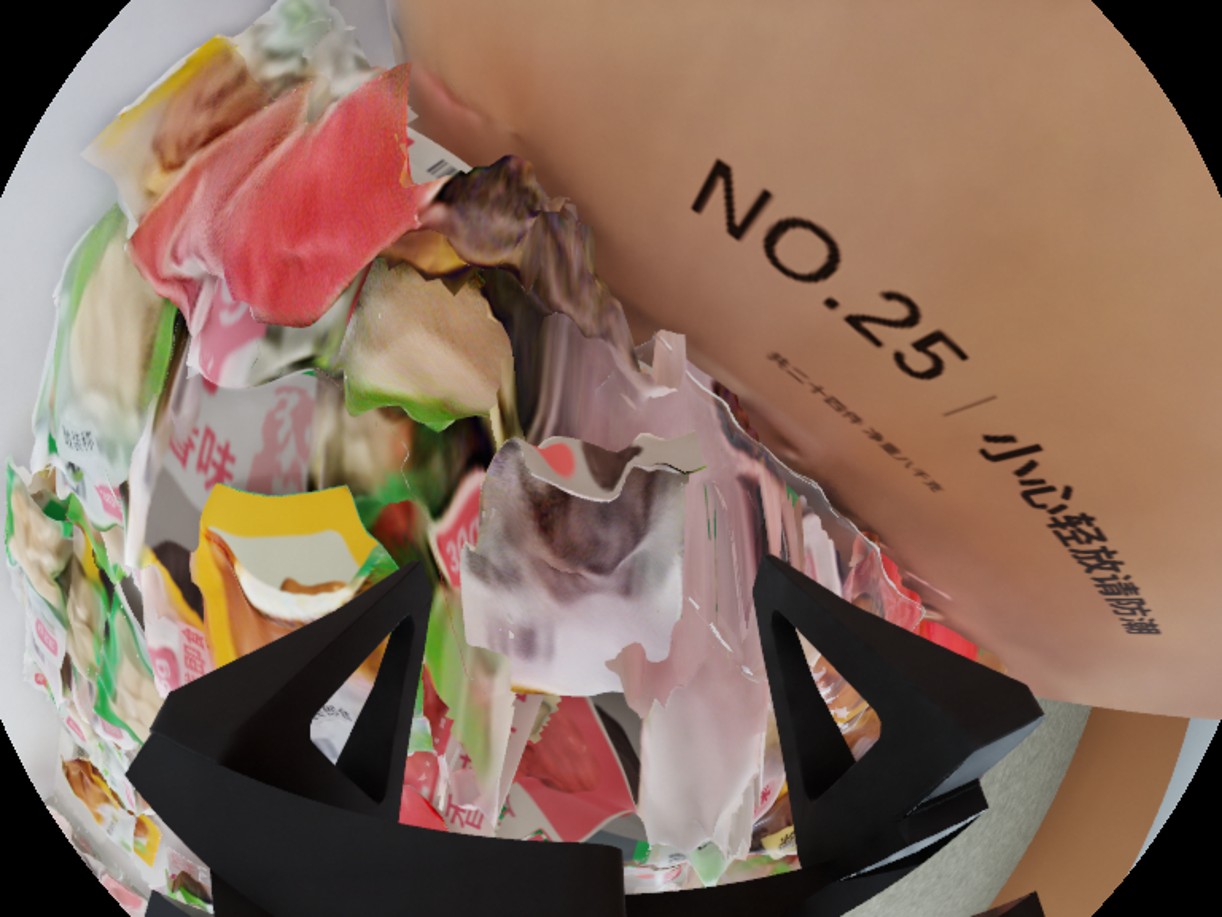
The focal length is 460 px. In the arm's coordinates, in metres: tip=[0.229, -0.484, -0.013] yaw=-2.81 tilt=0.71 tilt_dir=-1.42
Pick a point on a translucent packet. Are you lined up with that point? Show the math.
Translucent packet: at (537, 602)
Where the gripper would land if it went straight down: (577, 573)
Error right in the image ≈ -0.013 m
Error up in the image ≈ -0.010 m
Image right, in the arm's axes = (cos(yaw), sin(yaw)) = (cos(-2.81), sin(-2.81)) = (-0.946, -0.326)
Image up, in the arm's axes = (-sin(yaw), cos(yaw)) = (0.326, -0.946)
Move = error right · image right + error up · image up = -0.013 · (-0.946, -0.326) + (-0.010) · (0.326, -0.946) = (0.009, 0.014) m
Goal = tip + move = (0.229, -0.484) + (0.009, 0.014) = (0.238, -0.470) m
Length of the move = √(0.009² + 0.014²) = 0.017 m
Lined up (within 0.02 m)? 0.017 < 0.02, so yes
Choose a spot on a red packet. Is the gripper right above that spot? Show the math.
Red packet: at (298, 230)
Where the gripper would land if it went straight down: (577, 573)
Error right in the image ≈ -0.095 m
Error up in the image ≈ 0.100 m
Image right, in the arm's axes = (cos(yaw), sin(yaw)) = (cos(-2.81), sin(-2.81)) = (-0.946, -0.326)
Image up, in the arm's axes = (-sin(yaw), cos(yaw)) = (0.326, -0.946)
Move = error right · image right + error up · image up = -0.095 · (-0.946, -0.326) + 0.100 · (0.326, -0.946) = (0.122, -0.064) m
Goal = tip + move = (0.229, -0.484) + (0.122, -0.064) = (0.351, -0.548) m
Length of the move = √(0.122² + (-0.064)²) = 0.138 m
Lined up (within 0.02 m)? 0.138 ≥ 0.02, so no
